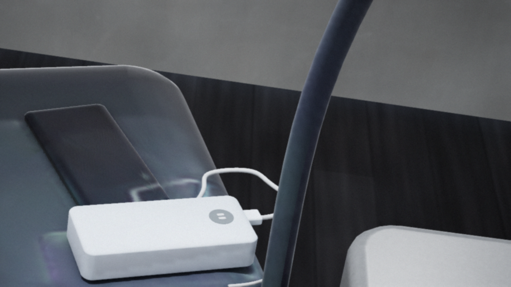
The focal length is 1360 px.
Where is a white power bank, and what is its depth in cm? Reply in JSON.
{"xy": [169, 242], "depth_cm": 109.3}
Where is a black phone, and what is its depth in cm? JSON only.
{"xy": [111, 170], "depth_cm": 120.7}
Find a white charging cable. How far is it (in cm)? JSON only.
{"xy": [200, 194], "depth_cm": 119.8}
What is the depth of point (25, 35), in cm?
223.2
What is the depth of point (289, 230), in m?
1.070
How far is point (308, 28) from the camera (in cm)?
220.8
